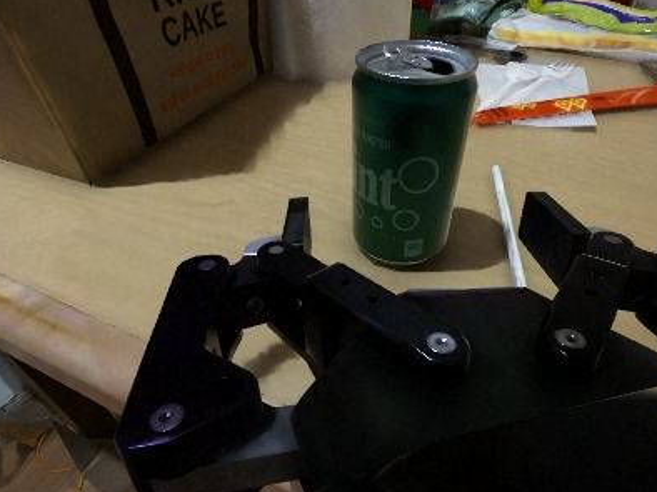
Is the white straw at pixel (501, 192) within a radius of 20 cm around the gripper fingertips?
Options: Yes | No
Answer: Yes
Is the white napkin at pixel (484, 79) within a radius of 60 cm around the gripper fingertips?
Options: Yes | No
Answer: Yes
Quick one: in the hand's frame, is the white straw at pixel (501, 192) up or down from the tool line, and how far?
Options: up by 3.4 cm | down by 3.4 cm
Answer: down by 3.4 cm
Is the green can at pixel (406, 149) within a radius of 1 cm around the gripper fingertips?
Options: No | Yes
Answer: No
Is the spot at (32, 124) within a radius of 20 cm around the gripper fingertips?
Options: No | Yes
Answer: No
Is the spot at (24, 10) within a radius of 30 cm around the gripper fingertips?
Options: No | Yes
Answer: Yes
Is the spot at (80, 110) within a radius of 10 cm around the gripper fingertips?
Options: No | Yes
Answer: No
